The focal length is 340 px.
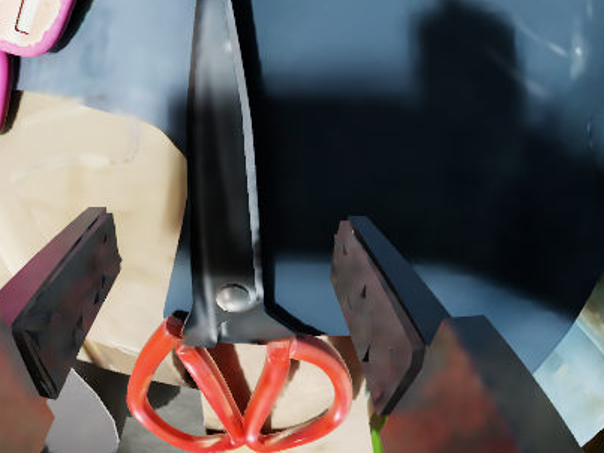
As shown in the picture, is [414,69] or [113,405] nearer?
[414,69]

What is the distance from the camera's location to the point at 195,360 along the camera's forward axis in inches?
4.29

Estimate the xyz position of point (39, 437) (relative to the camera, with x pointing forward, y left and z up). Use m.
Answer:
(0.031, 0.037, -0.031)

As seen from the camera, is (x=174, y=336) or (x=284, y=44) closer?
(x=284, y=44)

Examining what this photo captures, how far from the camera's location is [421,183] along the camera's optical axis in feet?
0.34

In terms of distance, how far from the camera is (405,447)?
39 millimetres

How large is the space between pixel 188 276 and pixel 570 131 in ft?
0.46

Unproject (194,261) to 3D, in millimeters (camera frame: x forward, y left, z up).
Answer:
(91, 30, -10)

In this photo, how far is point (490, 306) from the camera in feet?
0.37

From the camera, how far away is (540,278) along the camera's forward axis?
0.327 ft

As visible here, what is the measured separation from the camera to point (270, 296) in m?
0.11

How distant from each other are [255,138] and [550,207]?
0.10m

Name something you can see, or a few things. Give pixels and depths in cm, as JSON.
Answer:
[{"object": "red handled scissors", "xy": [215, 315], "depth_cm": 10.1}]

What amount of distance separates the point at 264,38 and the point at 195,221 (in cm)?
5.2

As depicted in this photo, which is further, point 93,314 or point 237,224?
point 237,224

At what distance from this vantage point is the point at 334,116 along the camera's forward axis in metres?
0.09

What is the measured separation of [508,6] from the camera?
0.09 m

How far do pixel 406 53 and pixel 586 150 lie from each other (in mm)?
69
